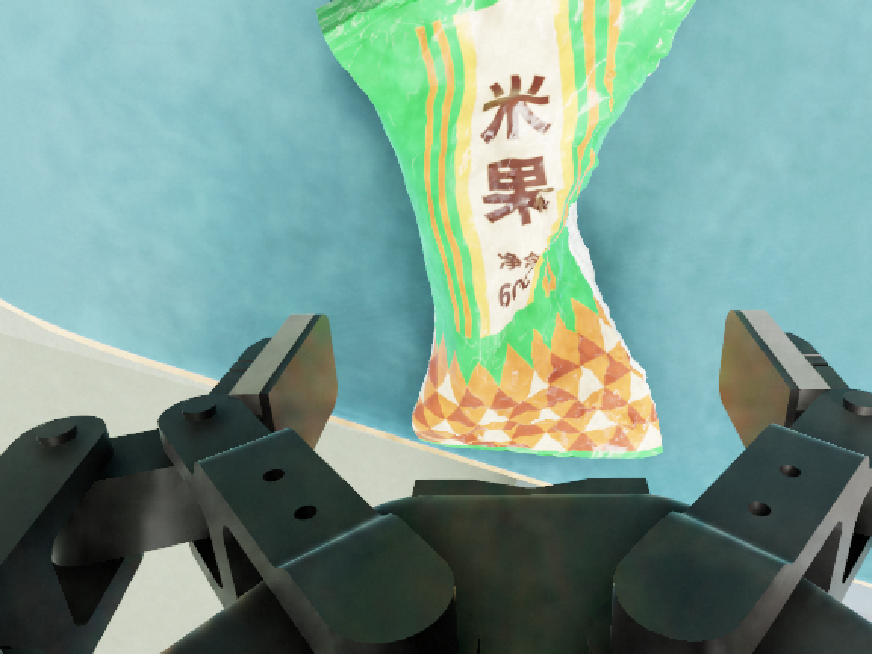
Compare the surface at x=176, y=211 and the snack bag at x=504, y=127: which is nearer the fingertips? The snack bag.
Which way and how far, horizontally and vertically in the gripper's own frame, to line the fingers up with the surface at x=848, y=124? Right 11.6 cm, then up 3.2 cm.
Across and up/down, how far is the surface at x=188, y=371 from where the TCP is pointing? Left 14.1 cm, then down 6.9 cm.
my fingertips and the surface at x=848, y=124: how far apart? 16.5 cm.
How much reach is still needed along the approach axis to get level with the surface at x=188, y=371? 11.5 cm.
